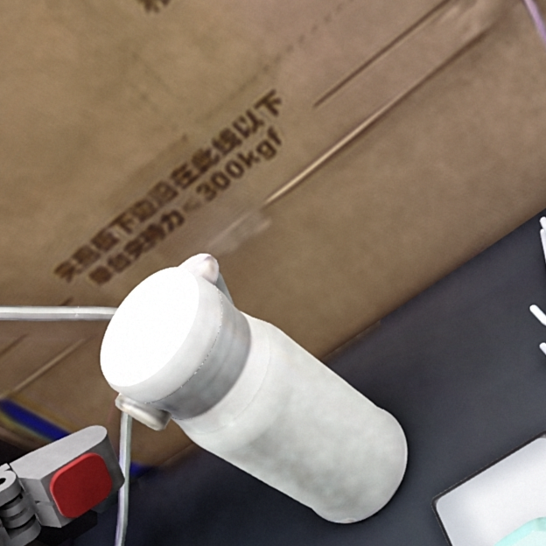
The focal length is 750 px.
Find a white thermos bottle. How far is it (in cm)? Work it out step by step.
Pixel: (355, 455)
Edges: (265, 482), (337, 375)
Size in the image = √((337 - 265)² + (482 - 375)²) = 129 px
Physical size ≈ 6.3 cm
Distance = focal length × physical size / size in the image = 750 × 6.3 / 129 = 36.6 cm
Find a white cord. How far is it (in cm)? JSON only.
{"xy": [87, 313], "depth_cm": 38.6}
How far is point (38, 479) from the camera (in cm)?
38.0
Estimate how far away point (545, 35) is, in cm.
36.6
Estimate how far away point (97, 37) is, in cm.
31.6
